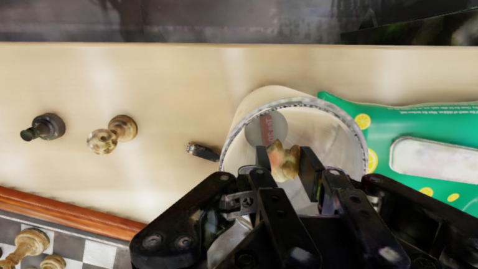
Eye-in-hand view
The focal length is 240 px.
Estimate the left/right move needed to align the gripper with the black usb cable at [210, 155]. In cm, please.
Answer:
6.4 centimetres to the left.
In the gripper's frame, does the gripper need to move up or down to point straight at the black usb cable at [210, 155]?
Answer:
Down.
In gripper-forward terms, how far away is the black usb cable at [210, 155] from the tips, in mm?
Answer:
Roughly 95 millimetres.
